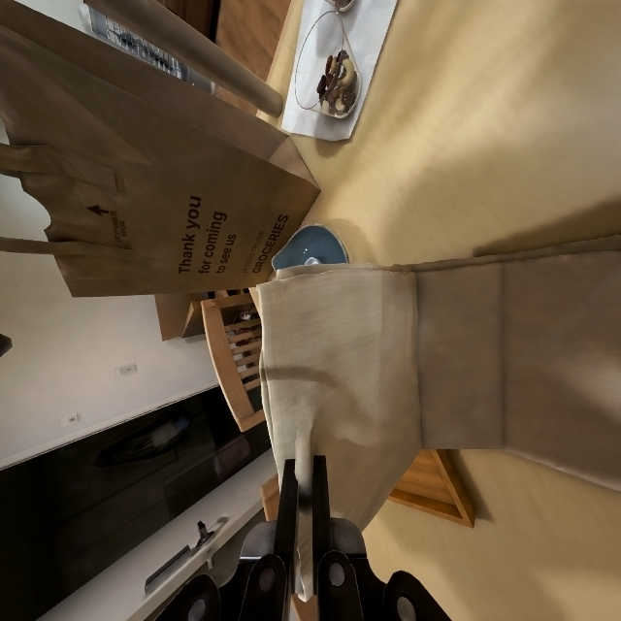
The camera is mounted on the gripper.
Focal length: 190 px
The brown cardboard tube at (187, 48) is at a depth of 29.0 cm.
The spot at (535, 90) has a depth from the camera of 17.6 cm.
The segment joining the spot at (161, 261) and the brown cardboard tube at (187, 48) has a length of 32.2 cm.
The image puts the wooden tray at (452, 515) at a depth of 25.6 cm.
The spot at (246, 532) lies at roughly 124.4 cm from the camera.
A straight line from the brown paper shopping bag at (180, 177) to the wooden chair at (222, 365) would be 57.7 cm long.
